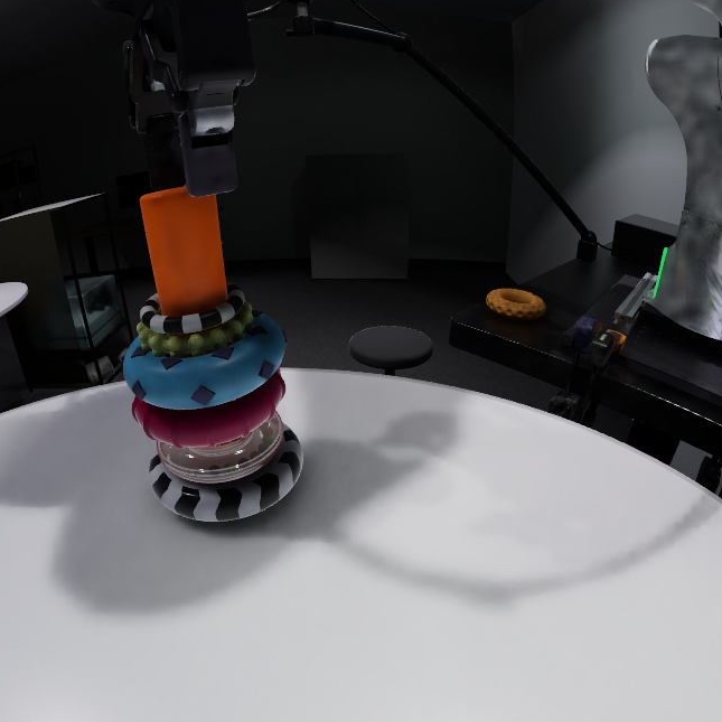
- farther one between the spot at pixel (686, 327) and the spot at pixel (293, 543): The spot at pixel (686, 327).
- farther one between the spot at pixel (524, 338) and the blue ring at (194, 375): The spot at pixel (524, 338).
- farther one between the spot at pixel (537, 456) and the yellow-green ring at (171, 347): The spot at pixel (537, 456).
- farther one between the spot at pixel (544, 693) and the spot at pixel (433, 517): The spot at pixel (433, 517).
